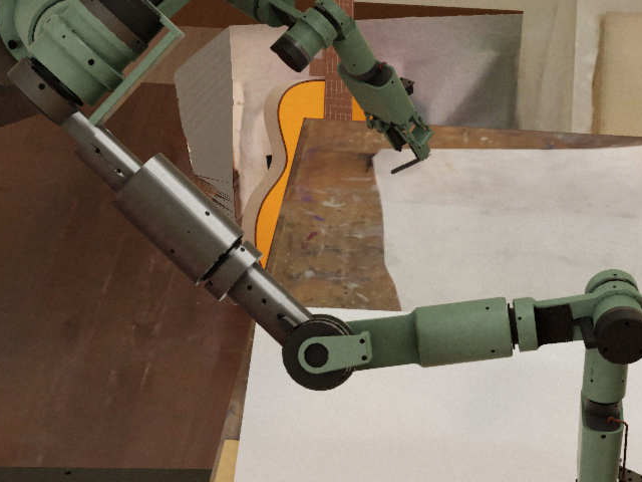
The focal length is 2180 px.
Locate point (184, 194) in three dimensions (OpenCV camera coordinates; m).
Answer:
(-0.137, -0.047, 2.176)

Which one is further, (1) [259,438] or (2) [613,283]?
(1) [259,438]

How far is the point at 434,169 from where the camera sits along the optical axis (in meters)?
3.346

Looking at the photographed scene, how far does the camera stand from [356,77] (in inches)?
125.44

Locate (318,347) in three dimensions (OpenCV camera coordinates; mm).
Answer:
(-2, 104, 2125)

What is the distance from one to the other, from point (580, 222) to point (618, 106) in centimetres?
109.6

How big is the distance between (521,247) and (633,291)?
90.1cm

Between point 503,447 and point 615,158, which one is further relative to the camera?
point 615,158

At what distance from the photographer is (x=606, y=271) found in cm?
225.9

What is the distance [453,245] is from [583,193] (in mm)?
271

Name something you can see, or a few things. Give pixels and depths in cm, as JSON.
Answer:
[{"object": "tan rectangular board", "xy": [229, 473], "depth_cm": 258.7}]

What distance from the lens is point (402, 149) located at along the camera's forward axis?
340.8 cm

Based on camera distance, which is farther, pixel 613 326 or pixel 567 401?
pixel 567 401

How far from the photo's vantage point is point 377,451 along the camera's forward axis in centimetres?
262.8

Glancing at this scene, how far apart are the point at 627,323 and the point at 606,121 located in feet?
6.950

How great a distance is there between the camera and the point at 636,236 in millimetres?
3159

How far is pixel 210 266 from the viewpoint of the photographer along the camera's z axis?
217.1 cm

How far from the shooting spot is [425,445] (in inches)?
104.03
